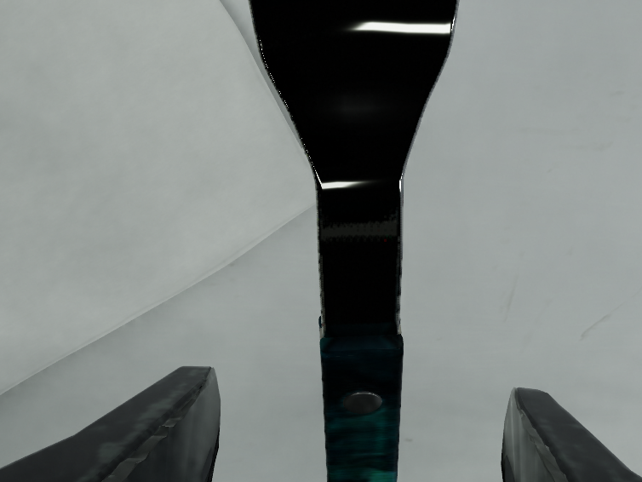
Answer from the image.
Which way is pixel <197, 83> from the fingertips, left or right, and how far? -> 0.049m left
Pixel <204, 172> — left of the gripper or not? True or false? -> true
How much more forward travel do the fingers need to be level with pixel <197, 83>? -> 0.129m
